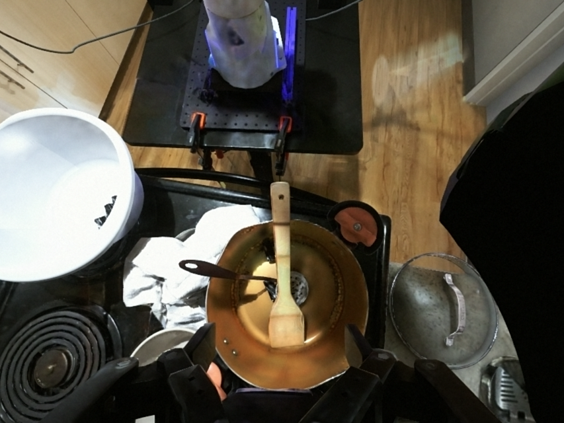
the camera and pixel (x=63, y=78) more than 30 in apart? yep
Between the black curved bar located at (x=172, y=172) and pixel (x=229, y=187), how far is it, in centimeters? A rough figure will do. approx. 89 cm
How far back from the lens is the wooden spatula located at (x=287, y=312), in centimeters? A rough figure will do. approx. 38 cm
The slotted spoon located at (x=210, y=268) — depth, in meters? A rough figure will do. approx. 0.30 m
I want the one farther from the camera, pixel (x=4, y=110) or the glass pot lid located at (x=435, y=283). pixel (x=4, y=110)
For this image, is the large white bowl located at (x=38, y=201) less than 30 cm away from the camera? nope
